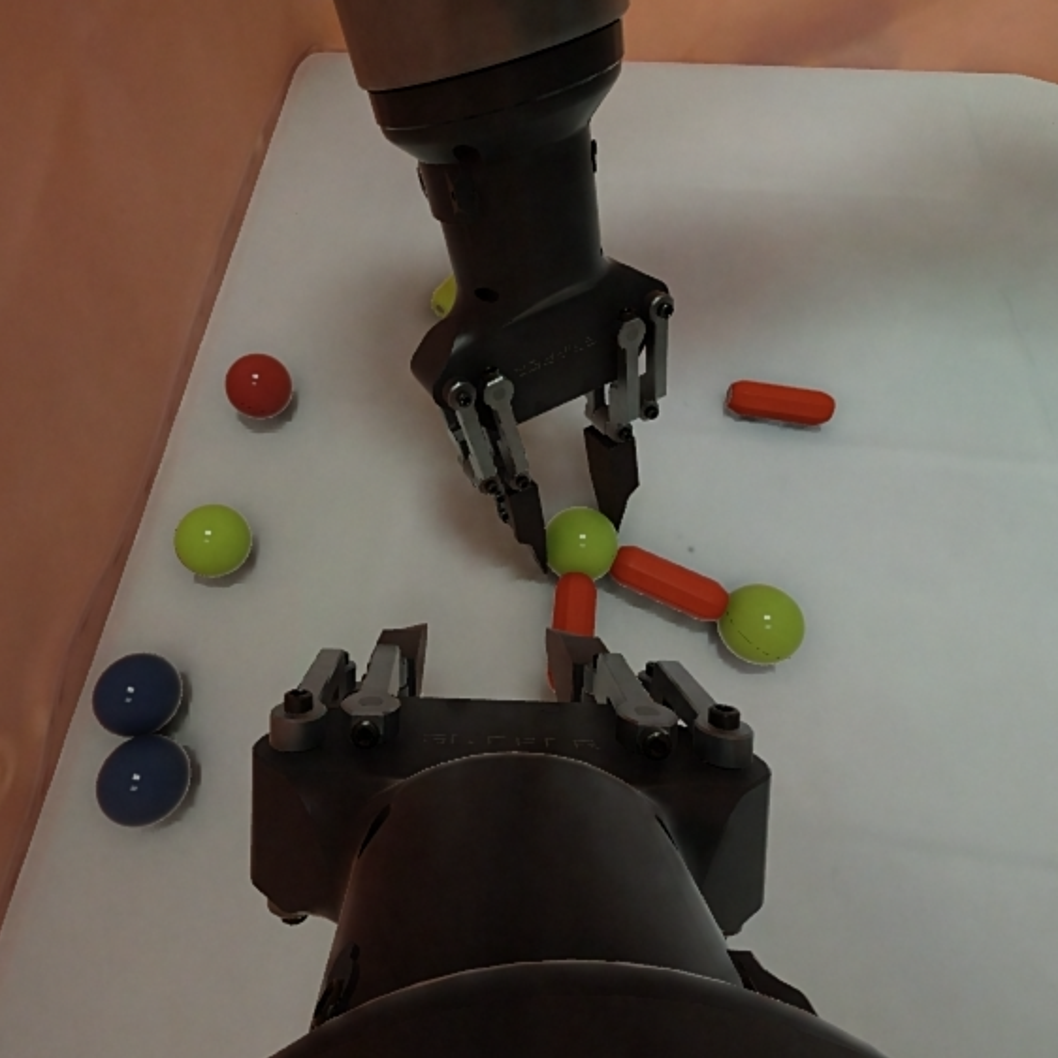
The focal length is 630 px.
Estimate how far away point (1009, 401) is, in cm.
33.6
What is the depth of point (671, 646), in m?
0.289
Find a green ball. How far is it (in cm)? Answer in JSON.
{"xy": [211, 533], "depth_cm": 28.4}
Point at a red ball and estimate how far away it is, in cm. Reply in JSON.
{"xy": [260, 400], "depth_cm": 32.2}
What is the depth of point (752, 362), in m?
0.352
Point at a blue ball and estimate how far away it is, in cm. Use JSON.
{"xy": [157, 693], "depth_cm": 26.0}
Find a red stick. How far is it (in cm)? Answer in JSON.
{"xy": [667, 588], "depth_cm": 27.3}
